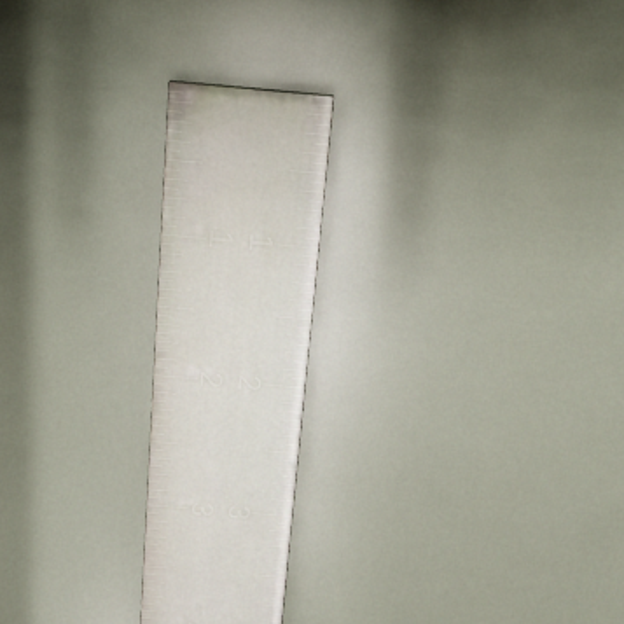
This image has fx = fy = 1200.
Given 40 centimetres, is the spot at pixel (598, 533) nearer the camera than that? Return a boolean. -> True
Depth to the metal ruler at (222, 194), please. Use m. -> 0.193
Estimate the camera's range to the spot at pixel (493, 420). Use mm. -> 211
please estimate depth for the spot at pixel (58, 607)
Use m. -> 0.227
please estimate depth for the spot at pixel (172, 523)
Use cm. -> 21.7
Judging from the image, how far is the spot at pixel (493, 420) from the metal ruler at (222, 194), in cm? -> 6.2
